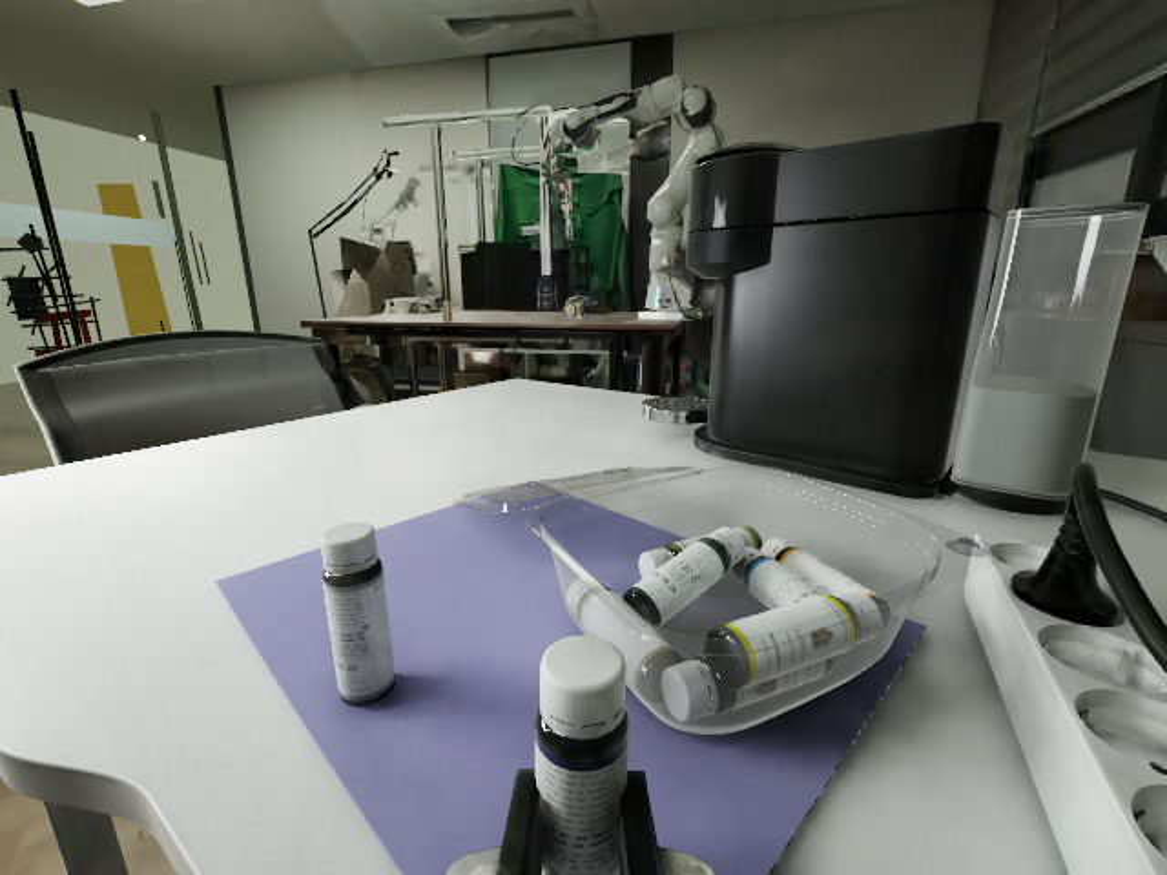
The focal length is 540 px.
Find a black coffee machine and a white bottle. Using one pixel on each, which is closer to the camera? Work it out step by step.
Black coffee machine: pixel (883, 256), depth ≈ 45.5 cm
White bottle: pixel (659, 598), depth ≈ 27.3 cm
Compare the depths: 27.3 < 45.5
Closer: white bottle
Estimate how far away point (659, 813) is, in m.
0.187
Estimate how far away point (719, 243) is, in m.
0.533
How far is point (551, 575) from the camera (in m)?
0.343
